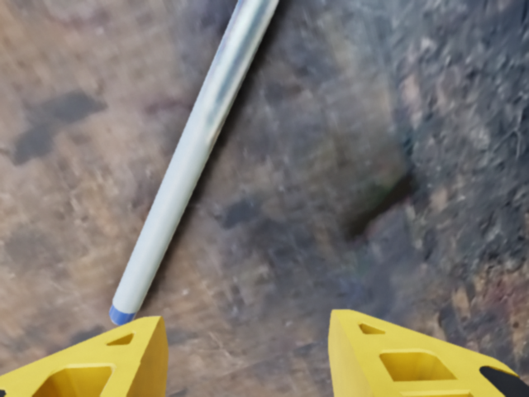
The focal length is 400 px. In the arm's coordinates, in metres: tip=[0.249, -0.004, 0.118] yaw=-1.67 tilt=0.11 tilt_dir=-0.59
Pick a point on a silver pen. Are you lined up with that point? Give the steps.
Silver pen: at (223, 74)
Spot straight below the gripper: (240, 241)
Offset right in the image ≈ -0.003 m
Offset up in the image ≈ 0.055 m
Image right, in the arm's axes = (cos(yaw), sin(yaw)) = (cos(-1.67), sin(-1.67)) = (-0.099, -0.995)
Image up, in the arm's axes = (-sin(yaw), cos(yaw)) = (0.995, -0.099)
Move = offset right * image right + offset up * image up = -0.003 * (-0.099, -0.995) + 0.055 * (0.995, -0.099) = (0.055, -0.002) m
New position = tip + move = (0.249, -0.004) + (0.055, -0.002) = (0.304, -0.006) m
Distance to move = sqrt(0.055^2 + (-0.002)^2) = 0.055 m
Lined up (within 0.02 m)? 0.055 >= 0.02, so no
